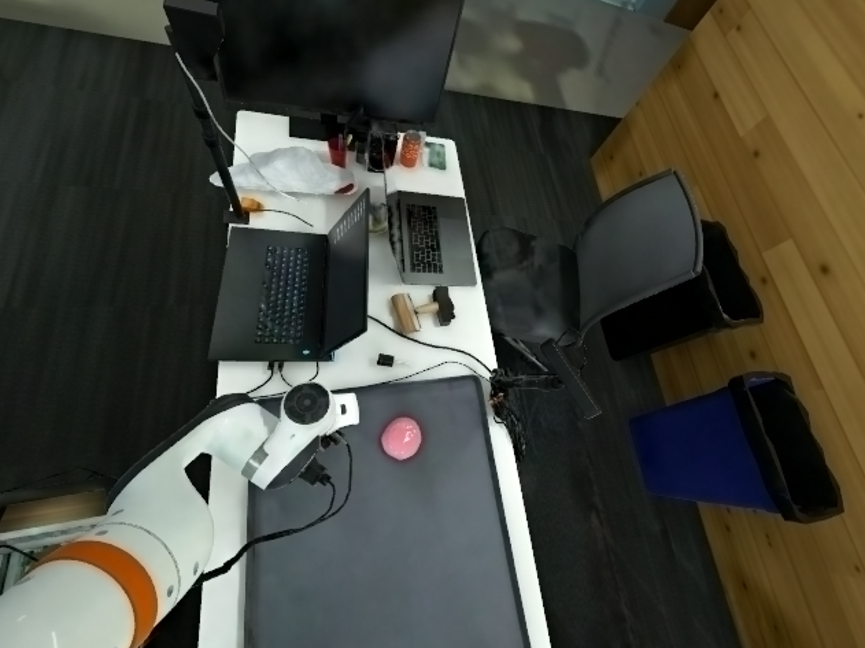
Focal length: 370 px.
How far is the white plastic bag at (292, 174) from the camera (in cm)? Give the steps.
Actual span ≈ 13.1 cm
Edges: (291, 191), (294, 146)
Apparent span = √((294 - 291)² + (191 - 146)²) = 45 px
Distance = focal length × actual span / apparent span = 370 × 13.1 / 45 = 107.7 cm
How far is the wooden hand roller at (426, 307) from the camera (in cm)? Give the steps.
Actual span ≈ 18.0 cm
Edges: (396, 315), (452, 302)
Apparent span = √((452 - 396)² + (315 - 302)²) = 57 px
Distance = focal length × actual span / apparent span = 370 × 18.0 / 57 = 116.8 cm
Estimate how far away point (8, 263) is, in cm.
150.6
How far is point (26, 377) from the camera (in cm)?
139.0
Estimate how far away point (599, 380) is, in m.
2.18
